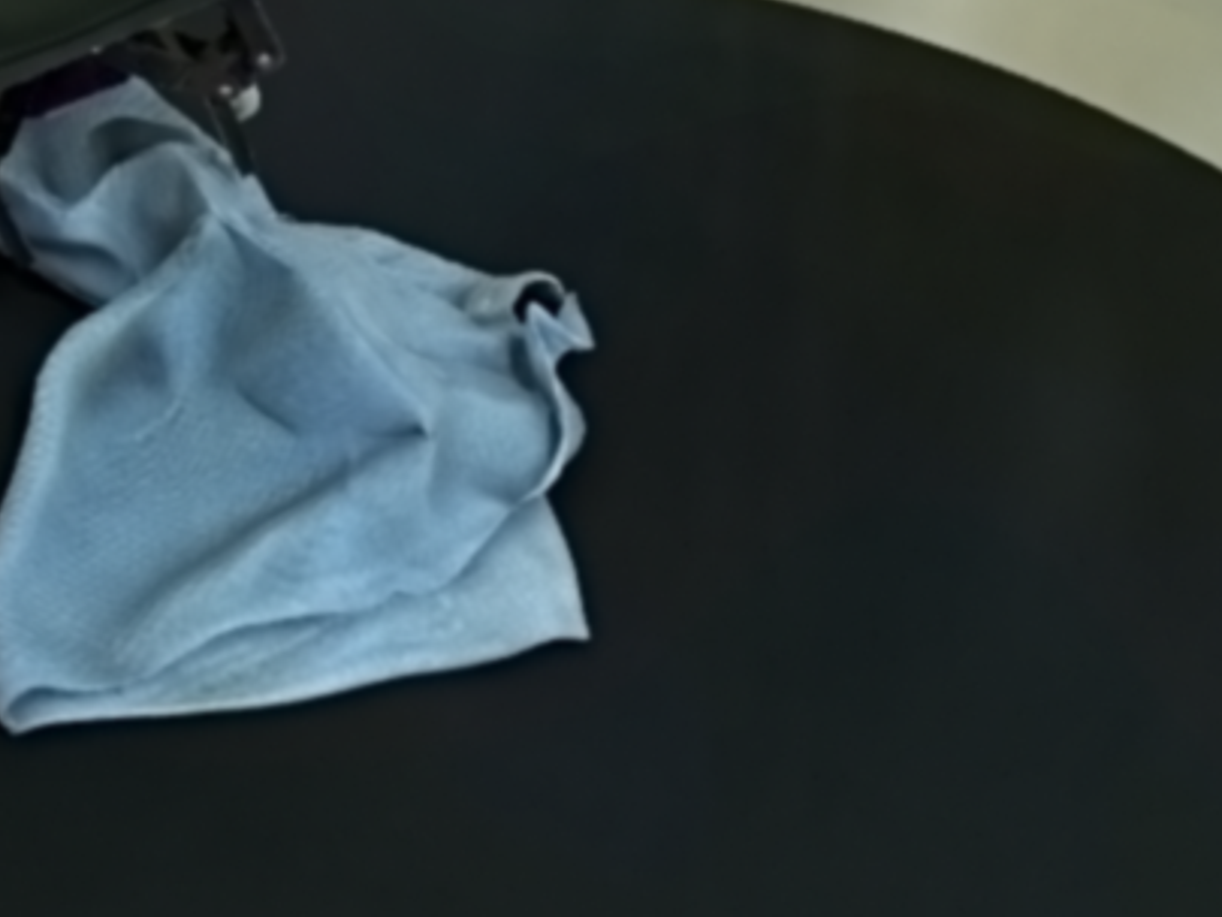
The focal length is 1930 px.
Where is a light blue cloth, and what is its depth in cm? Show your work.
Pixel: (248, 553)
Edge pixels: (33, 404), (582, 416)
Size in the image = √((582 − 33)² + (416 − 404)²) = 549 px
Actual size ≈ 21.1 cm
Depth = focal length × actual size / size in the image = 1930 × 21.1 / 549 = 74.2 cm
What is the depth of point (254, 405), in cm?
76.6
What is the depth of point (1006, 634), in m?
0.807
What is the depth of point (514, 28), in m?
1.018
